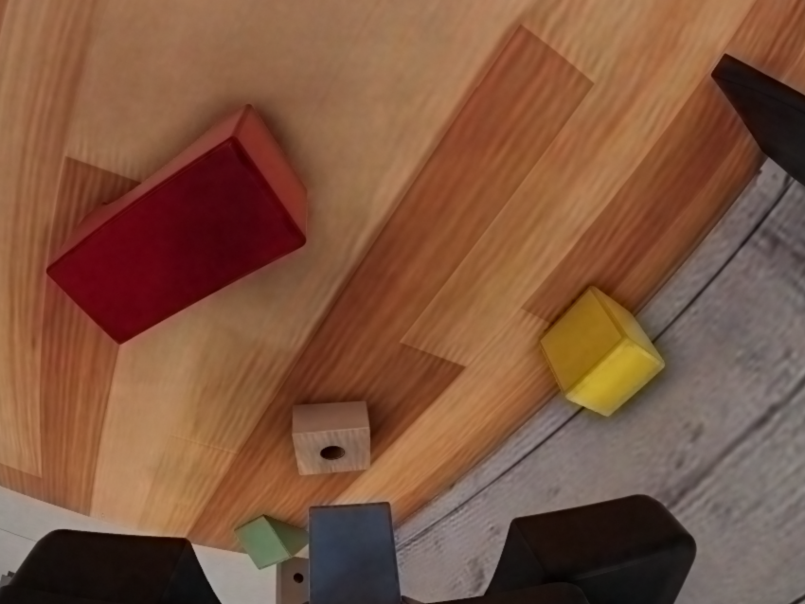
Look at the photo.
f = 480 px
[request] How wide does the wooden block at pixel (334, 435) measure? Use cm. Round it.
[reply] Best guess: 3 cm.
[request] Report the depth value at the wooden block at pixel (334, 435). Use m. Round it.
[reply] Somewhere near 0.17 m.
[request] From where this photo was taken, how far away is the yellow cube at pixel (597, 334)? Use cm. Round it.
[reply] Around 14 cm.
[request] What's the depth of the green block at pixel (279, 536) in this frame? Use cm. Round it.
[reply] The camera is 24 cm from the green block at pixel (279, 536).
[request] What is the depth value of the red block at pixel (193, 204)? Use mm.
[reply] Roughly 94 mm from the viewpoint.
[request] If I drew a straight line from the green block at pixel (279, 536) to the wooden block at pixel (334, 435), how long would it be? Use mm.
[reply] 102 mm or so.
